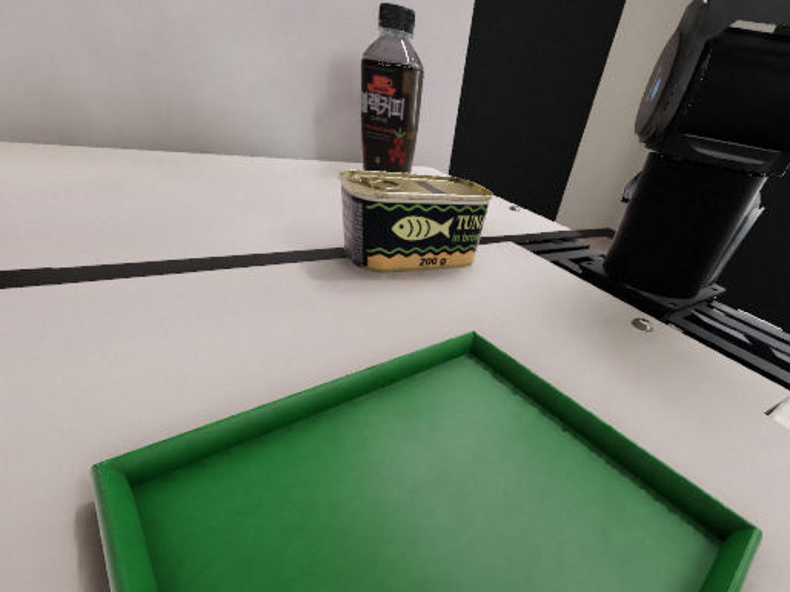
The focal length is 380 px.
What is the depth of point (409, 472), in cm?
11.7
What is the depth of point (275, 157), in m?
0.477
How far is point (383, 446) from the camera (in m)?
0.124
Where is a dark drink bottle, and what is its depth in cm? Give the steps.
Location: (395, 97)
Endpoints: (361, 99), (420, 101)
Span in pixels = √((420 - 361)² + (101 - 99)²) = 59 px
Real span ≈ 6.8 cm
Distance = focal length · real span / span in pixels = 380 · 6.8 / 59 = 43.8 cm
